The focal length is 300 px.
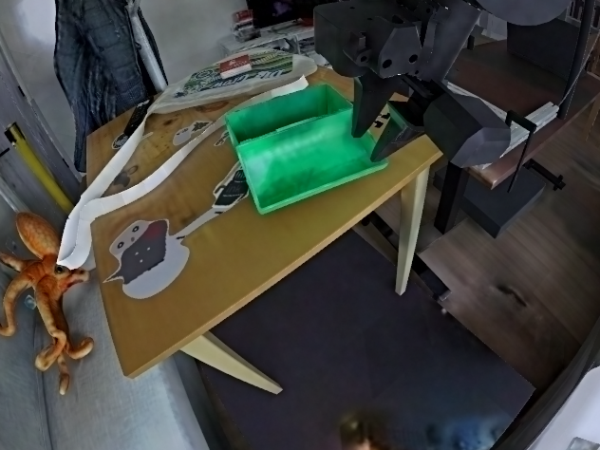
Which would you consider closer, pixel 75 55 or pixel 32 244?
pixel 75 55

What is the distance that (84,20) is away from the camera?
1.589ft

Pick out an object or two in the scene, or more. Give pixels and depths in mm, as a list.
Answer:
- green box (314,140): 315 mm
- tote bag (265,65): 585 mm

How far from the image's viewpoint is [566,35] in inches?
25.45

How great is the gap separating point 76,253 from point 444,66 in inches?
18.71

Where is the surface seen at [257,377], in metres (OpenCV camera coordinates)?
(-0.079, 0.278, 0.497)

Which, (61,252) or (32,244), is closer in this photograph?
(61,252)

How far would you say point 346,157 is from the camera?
0.314 metres

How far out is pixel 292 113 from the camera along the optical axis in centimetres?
36.8

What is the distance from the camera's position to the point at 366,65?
14.1cm

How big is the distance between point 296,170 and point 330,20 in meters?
0.180

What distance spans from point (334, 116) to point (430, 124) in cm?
15.9

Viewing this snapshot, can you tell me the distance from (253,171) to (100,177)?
0.905 feet

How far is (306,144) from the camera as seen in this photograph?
314 mm

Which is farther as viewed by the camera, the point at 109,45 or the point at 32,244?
the point at 32,244

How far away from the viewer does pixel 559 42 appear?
0.697m

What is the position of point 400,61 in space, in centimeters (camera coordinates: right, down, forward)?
(5.2, -8.6, 13.6)

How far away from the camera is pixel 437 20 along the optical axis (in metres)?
0.138
